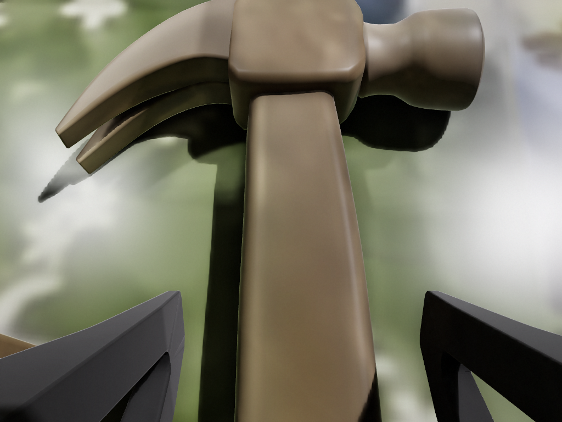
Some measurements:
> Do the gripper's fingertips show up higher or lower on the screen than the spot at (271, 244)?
lower
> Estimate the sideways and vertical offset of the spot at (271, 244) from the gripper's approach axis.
left 7 millimetres, then up 12 millimetres
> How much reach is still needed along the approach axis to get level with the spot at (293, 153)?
~29 millimetres
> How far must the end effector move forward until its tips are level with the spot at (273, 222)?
~16 millimetres
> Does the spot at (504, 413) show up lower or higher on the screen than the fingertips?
lower
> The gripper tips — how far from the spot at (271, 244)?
~18 millimetres
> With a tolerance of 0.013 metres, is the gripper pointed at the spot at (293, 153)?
nope
